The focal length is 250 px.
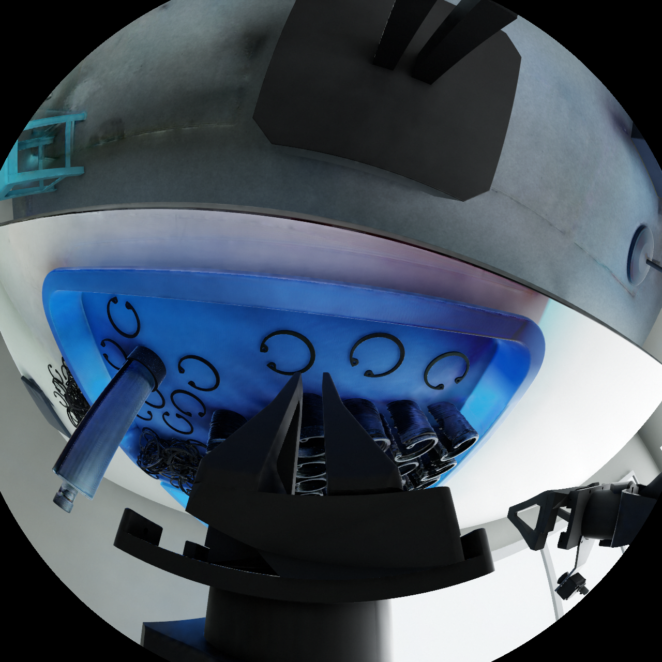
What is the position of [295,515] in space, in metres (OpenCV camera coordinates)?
(-0.009, 0.044, 0.049)

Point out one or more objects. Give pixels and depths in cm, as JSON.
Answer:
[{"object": "upright cylinder", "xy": [101, 440], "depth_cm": 9.8}, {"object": "blue tray", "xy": [176, 300], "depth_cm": 14.2}, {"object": "circlip", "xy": [311, 350], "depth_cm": 15.9}]

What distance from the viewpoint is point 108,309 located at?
143 mm

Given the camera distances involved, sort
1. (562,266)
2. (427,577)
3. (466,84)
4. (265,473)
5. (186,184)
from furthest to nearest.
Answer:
(562,266) → (186,184) → (466,84) → (265,473) → (427,577)

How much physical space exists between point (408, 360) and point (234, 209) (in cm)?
14.2

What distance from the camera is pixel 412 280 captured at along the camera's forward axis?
0.138 meters

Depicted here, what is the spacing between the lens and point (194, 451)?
0.245m

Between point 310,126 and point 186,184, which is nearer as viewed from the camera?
point 310,126

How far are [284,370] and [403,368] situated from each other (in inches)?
3.24

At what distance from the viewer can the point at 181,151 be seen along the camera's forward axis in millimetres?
625

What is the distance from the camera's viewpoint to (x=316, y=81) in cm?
37.0

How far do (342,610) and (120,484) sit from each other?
31.03 inches

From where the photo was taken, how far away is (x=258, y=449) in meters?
0.067

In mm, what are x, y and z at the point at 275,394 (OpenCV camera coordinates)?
(-42, 48, 184)

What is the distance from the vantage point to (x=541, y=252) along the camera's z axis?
796 millimetres

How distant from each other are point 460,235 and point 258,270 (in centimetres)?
89.2

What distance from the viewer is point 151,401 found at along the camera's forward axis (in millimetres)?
199

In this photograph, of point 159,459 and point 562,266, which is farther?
point 562,266
